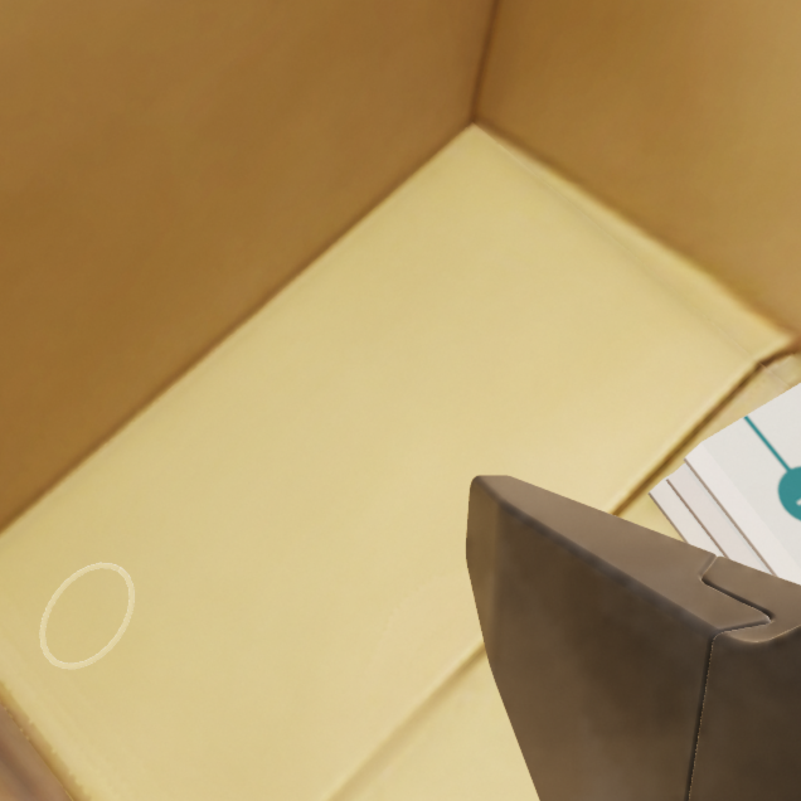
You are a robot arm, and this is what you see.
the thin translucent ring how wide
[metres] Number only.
0.041
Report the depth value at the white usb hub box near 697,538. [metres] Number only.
0.381
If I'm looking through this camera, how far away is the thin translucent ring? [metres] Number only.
0.387
